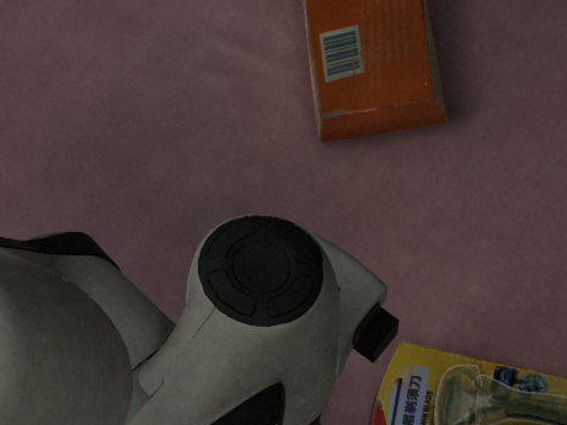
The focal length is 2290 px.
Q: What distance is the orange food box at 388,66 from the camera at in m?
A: ~1.63 m
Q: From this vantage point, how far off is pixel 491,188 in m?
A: ~1.65 m
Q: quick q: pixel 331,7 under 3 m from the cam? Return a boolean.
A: true
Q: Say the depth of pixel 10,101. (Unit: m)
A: ~1.69 m
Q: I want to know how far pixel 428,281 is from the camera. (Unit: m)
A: ~1.63 m
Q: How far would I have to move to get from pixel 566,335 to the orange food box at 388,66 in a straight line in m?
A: ~0.23 m
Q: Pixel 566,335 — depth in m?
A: ~1.61 m
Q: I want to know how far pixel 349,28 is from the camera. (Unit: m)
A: ~1.64 m
